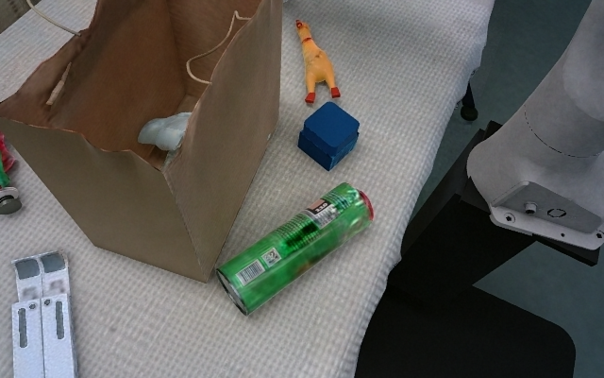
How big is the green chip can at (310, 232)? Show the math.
Real span ≈ 20.6 cm
Endpoints: (228, 295), (361, 195)
Span in the image = √((361 - 228)² + (295 - 195)²) = 166 px
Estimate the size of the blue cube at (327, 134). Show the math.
Real span ≈ 8.6 cm
Endpoints: (310, 157), (346, 112)
Span in the image = √((346 - 310)² + (157 - 112)²) = 58 px
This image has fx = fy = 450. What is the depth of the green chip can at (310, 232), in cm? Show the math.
Depth = focal length · real span / span in the image = 450 · 20.6 / 166 = 55.8 cm
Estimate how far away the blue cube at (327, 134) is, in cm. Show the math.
Depth = focal length · real span / span in the image = 450 · 8.6 / 58 = 66.7 cm
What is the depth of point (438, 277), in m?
0.91
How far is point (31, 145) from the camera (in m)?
0.36
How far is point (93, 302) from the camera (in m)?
0.55
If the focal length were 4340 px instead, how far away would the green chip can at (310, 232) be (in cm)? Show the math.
Depth = focal length · real span / span in the image = 4340 · 20.6 / 166 = 538.6 cm
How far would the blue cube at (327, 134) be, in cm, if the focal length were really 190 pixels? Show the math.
Depth = focal length · real span / span in the image = 190 · 8.6 / 58 = 28.2 cm
